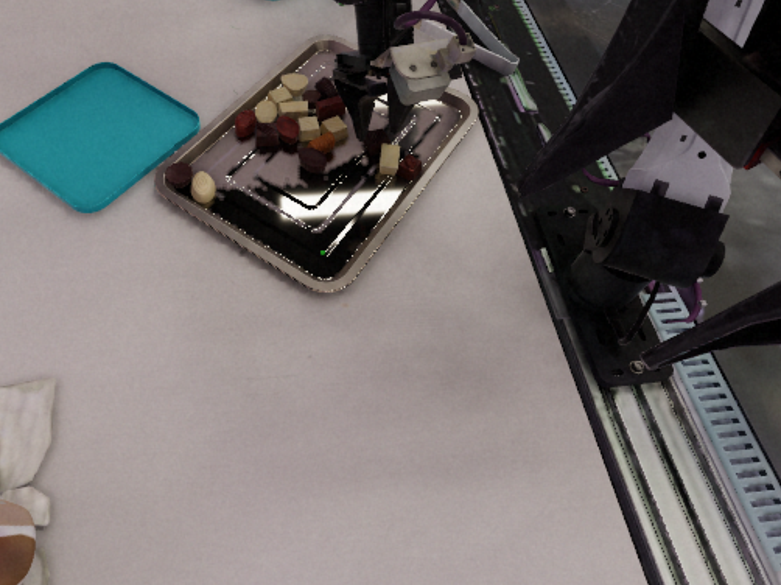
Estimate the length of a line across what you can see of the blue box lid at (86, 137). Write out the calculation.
Real span: about 19.0 cm
Endpoints: (34, 180), (152, 85)
Span in pixels = sqrt((152 - 34)^2 + (180 - 85)^2) = 151 px
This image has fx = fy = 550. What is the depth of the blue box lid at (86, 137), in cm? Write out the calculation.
Distance from the camera = focal length * real span / span in pixels = 550 * 19.0 / 151 = 69.2 cm
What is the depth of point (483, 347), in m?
0.524
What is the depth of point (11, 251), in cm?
56.9
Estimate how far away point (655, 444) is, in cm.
48.7
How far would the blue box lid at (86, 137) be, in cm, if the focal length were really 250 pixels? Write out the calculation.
Distance from the camera = focal length * real span / span in pixels = 250 * 19.0 / 151 = 31.5 cm
